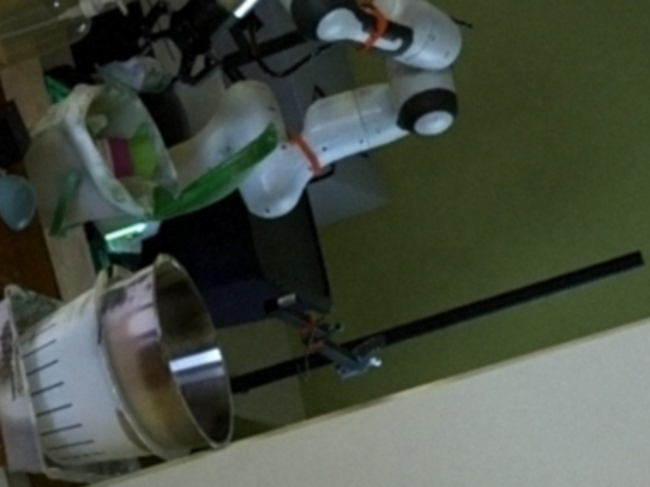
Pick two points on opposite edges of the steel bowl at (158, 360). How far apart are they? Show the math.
Real size ≈ 22.5 cm
Edges: (137, 272), (195, 447)
Size in pixels = √((195 - 137)² + (447 - 272)²) = 184 px
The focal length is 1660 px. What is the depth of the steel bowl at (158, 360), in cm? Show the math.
Distance from the camera = focal length · real size / size in pixels = 1660 · 22.5 / 184 = 203.0 cm
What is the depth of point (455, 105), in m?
2.898
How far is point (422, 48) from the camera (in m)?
2.788
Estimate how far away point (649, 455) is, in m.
1.857
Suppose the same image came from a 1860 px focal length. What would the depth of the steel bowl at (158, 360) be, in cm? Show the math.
Distance from the camera = focal length · real size / size in pixels = 1860 · 22.5 / 184 = 227.4 cm
